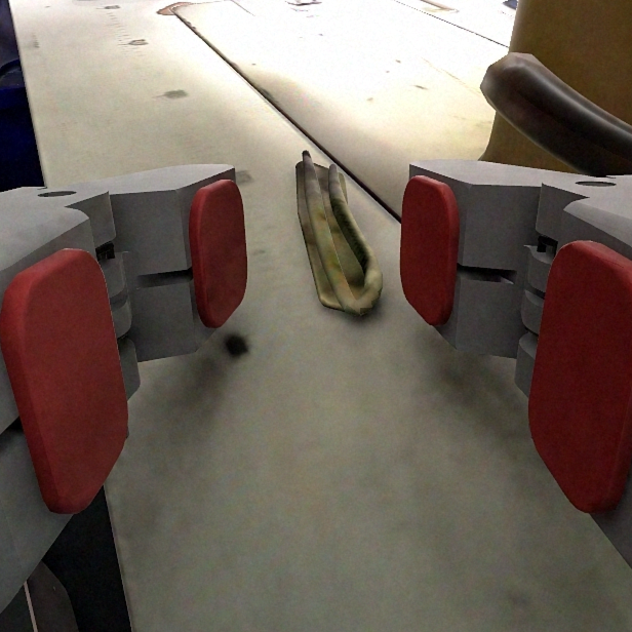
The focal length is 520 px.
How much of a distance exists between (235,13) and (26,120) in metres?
0.490

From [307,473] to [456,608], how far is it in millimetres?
40

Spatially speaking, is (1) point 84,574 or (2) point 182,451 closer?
(2) point 182,451

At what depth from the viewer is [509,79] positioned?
0.416 feet

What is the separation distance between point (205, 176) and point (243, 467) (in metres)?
0.066

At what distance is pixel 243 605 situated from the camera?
0.098 m

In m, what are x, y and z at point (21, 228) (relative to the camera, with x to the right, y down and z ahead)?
(-0.035, -0.010, 0.062)

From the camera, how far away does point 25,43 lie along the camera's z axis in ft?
1.144

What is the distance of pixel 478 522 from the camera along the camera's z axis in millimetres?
110

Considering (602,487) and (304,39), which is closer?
(602,487)

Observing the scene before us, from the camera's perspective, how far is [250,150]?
23.6 cm

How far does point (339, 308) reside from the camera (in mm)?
156

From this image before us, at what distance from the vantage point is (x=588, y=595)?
0.328 feet

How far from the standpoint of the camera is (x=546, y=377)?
0.071 m

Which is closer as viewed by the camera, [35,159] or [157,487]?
[157,487]

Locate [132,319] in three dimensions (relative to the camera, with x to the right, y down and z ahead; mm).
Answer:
(-36, 1, 103)

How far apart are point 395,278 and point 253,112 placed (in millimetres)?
146

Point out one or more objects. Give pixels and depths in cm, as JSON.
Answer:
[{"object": "folded olive strip", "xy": [348, 286], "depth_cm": 15.7}]
